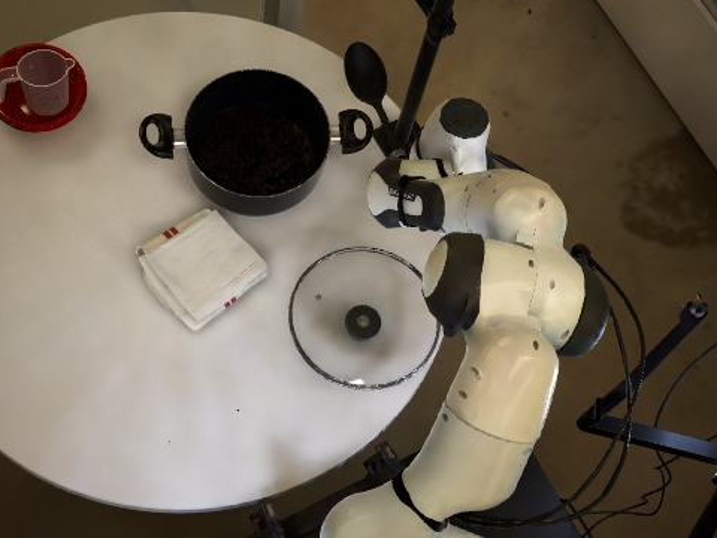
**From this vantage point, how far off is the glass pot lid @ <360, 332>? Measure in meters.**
About 1.99 metres.

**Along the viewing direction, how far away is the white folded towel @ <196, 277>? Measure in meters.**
About 2.00 metres.

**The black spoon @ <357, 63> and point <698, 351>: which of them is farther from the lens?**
Point <698, 351>.

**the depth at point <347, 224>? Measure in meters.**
About 2.10 metres.

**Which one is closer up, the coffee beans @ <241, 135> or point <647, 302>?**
The coffee beans @ <241, 135>.

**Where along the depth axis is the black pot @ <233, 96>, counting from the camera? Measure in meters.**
About 2.14 metres.

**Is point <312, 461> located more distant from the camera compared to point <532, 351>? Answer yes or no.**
Yes.

